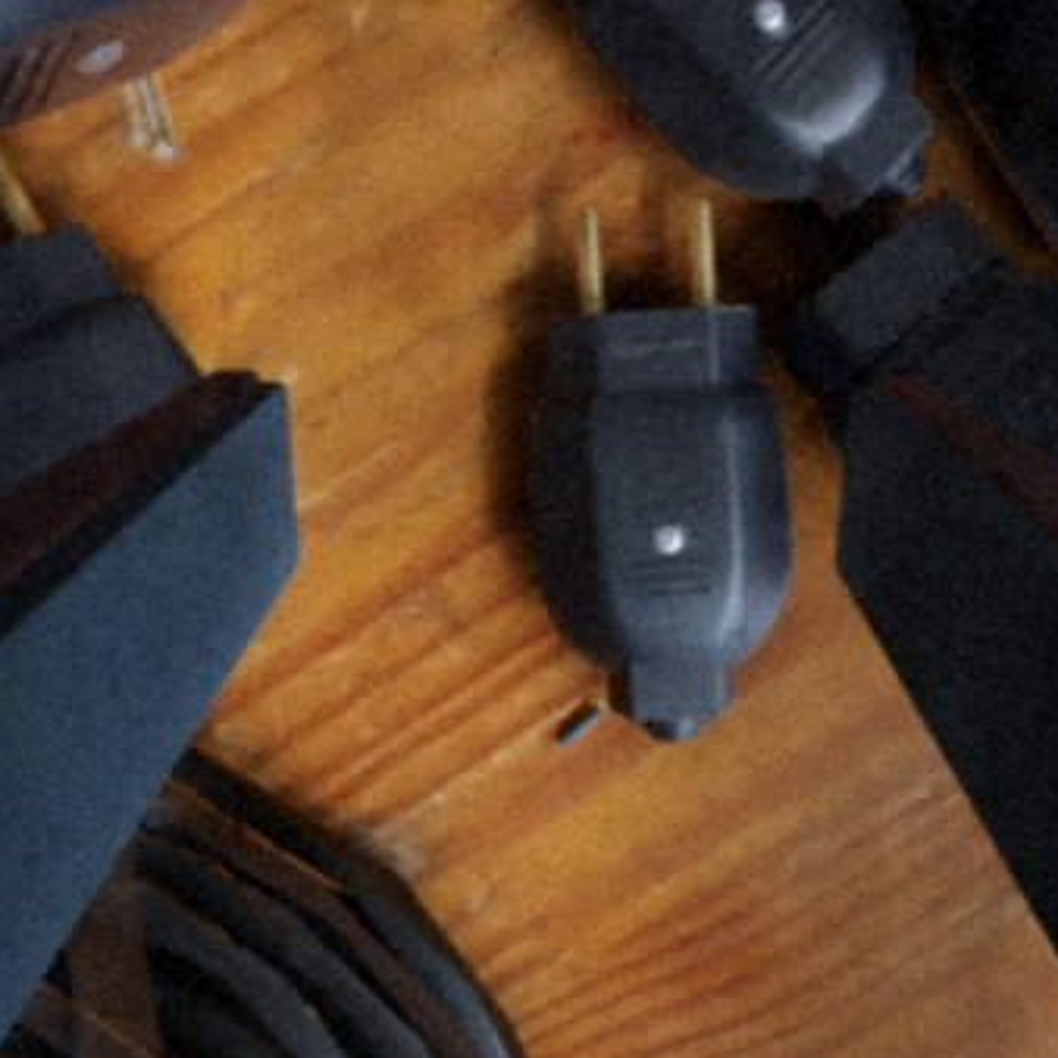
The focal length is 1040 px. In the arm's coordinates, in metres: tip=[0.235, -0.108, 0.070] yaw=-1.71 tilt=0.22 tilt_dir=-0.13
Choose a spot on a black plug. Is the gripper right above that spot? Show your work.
Black plug: at (662, 527)
Going straight down, the gripper lands at: (572, 425)
Gap right in the picture ≈ 0.014 m
Gap up in the picture ≈ -0.016 m
Picture right, in the arm's axes = (cos(yaw), sin(yaw)) = (cos(-1.71), sin(-1.71)) = (-0.139, -0.990)
Picture up, in the arm's axes = (-sin(yaw), cos(yaw)) = (0.990, -0.139)
Move = gap right × picture right + gap up × picture up = 0.014 × (-0.139, -0.990) + (-0.016) × (0.990, -0.139) = (-0.018, -0.012) m
Goal = tip + move = (0.235, -0.108) + (-0.018, -0.012) = (0.217, -0.120) m
Distance to move = √((-0.018)² + (-0.012)²) = 0.022 m
Lined up (within 0.02 m)? 0.022 ≥ 0.02, so no
